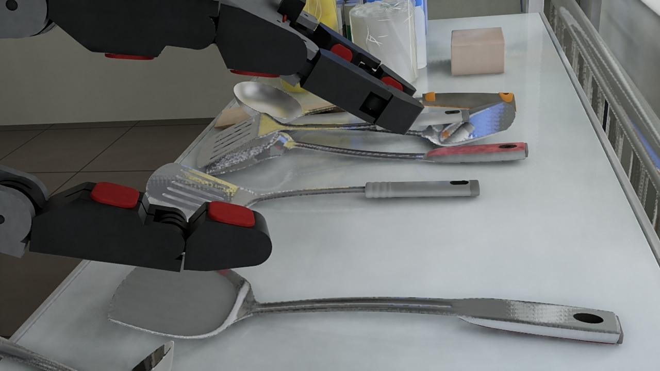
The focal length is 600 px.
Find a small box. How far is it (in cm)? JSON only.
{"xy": [485, 50], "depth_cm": 87.4}
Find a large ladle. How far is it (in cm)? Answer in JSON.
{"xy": [256, 95], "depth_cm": 82.3}
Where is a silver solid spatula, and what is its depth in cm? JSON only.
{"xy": [185, 293], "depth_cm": 47.2}
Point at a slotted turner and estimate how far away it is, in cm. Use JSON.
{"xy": [260, 130], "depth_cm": 70.1}
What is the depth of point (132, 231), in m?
0.364
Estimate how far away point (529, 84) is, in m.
0.832
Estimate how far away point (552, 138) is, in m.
0.673
